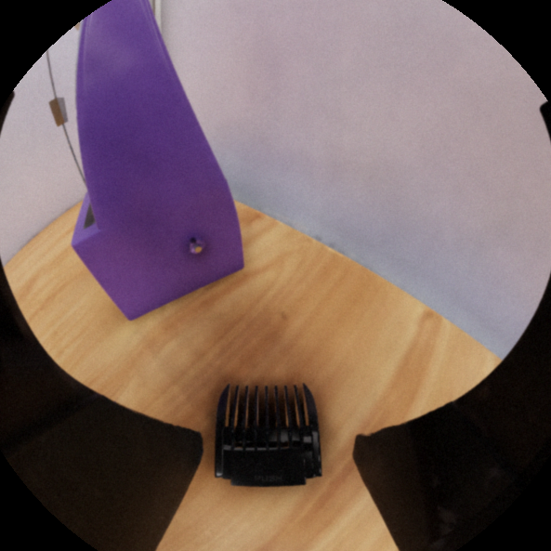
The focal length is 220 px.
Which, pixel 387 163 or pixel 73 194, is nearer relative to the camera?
pixel 387 163

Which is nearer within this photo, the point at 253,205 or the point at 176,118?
the point at 176,118

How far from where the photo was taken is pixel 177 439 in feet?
0.17

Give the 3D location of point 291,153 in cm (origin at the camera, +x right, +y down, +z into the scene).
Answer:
(1.5, -11.9, 19.7)

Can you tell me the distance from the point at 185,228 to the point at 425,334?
0.546ft

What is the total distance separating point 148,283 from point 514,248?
26.0 centimetres

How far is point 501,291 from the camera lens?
0.395 ft

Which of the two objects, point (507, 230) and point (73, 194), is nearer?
point (507, 230)

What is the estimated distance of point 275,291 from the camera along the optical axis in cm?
14.7

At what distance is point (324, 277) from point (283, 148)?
137 mm

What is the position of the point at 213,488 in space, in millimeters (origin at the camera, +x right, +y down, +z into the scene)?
(-30, 102, 70)

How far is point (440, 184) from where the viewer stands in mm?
122

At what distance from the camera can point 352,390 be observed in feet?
0.34

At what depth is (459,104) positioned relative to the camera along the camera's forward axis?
7.7 centimetres

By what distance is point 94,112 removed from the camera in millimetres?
53

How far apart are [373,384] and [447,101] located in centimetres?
18.4

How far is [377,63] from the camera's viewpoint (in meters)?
0.09
